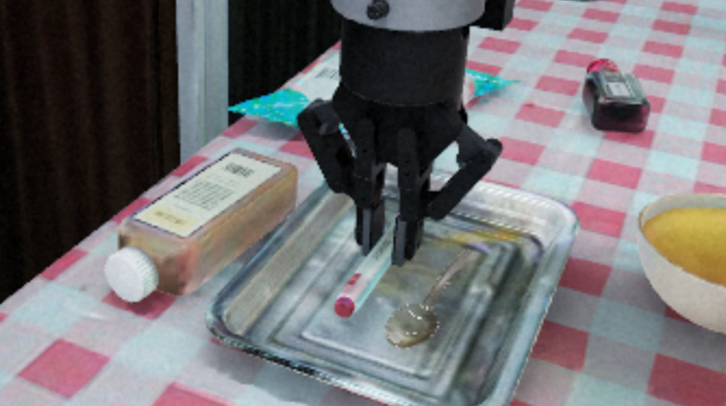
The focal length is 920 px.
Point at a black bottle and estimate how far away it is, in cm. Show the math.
Pixel: (605, 87)
Edges: (582, 102), (647, 102)
Size in the image = 647 - 582 = 65 px
Real size ≈ 5.9 cm
Distance = focal length · real size / size in the image = 920 · 5.9 / 65 = 83.5 cm
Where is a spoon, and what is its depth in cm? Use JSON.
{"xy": [409, 322], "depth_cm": 57.5}
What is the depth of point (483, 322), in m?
0.58
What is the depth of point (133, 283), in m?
0.58
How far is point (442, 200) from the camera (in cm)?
56.1
